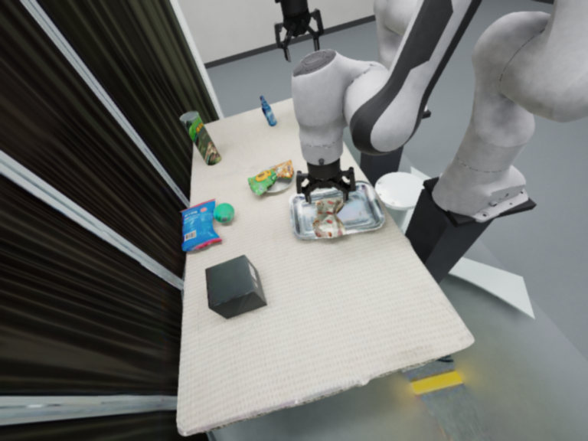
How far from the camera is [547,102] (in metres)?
0.34

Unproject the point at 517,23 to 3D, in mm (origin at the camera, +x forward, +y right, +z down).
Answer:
(383, 375, -330)

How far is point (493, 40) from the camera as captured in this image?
40.8 cm

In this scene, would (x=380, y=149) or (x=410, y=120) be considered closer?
(x=410, y=120)

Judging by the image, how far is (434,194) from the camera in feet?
2.15

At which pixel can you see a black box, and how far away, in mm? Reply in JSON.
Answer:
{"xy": [230, 279], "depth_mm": 522}

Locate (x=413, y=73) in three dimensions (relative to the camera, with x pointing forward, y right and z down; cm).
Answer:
(28.3, 14.7, -18.2)

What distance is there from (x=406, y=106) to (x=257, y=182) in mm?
546

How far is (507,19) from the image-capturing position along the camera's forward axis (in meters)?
0.40

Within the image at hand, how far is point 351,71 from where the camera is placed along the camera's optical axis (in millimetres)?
362

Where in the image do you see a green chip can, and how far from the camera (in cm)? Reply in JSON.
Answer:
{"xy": [203, 138], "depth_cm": 87.8}

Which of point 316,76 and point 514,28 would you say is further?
point 514,28

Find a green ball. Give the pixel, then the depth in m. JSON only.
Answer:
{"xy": [226, 216], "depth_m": 0.718}

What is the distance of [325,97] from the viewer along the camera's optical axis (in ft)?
1.19

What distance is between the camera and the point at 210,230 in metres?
0.71

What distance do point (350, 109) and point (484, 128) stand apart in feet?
1.03

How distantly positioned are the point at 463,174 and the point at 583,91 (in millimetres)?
247

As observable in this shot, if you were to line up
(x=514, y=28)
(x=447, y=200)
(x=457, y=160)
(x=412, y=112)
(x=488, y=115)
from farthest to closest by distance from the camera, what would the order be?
(x=447, y=200), (x=457, y=160), (x=488, y=115), (x=514, y=28), (x=412, y=112)

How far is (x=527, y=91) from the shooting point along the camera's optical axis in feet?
1.18

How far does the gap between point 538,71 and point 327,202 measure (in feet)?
1.55

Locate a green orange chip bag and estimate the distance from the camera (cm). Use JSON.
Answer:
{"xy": [257, 181], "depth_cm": 78.0}
